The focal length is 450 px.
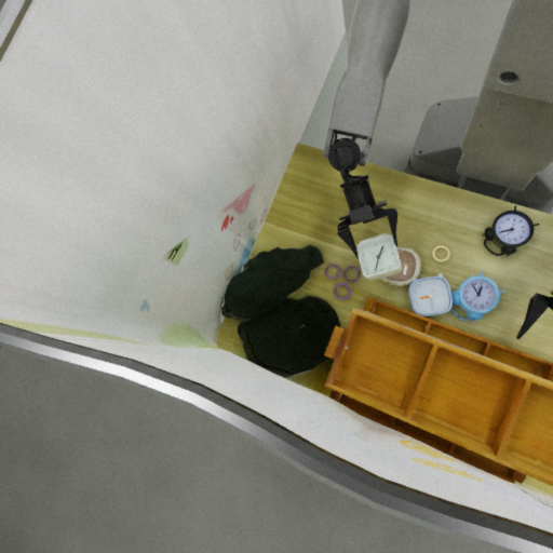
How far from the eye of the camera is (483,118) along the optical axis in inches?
34.38

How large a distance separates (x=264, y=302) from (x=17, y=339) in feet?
2.60

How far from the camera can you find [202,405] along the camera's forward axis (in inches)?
11.69

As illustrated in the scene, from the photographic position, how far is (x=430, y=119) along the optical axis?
1.53 m

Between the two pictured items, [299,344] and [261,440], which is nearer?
[261,440]

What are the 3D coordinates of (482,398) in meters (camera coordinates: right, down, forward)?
(0.316, 0.187, 0.688)

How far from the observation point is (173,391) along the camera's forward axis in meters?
0.30

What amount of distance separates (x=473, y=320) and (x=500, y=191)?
1.267 feet

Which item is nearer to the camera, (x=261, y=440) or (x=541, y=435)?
(x=261, y=440)

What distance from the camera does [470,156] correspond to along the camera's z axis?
40.54 inches

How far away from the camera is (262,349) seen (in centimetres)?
108.0

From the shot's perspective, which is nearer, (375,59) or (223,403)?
(223,403)

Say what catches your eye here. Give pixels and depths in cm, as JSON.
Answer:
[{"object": "light blue square alarm clock", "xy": [425, 292], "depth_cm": 103.9}, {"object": "black cloth", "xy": [270, 277], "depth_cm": 110.8}, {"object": "black round alarm clock", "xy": [514, 229], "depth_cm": 101.6}, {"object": "light blue round alarm clock", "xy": [482, 287], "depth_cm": 100.9}, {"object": "white square alarm clock", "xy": [380, 265], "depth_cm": 96.7}]

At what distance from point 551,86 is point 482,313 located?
516mm

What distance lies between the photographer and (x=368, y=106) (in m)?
0.88

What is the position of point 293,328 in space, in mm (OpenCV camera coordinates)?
(39, 123, 1055)

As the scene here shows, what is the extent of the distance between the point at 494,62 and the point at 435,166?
0.92m

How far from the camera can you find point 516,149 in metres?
0.93
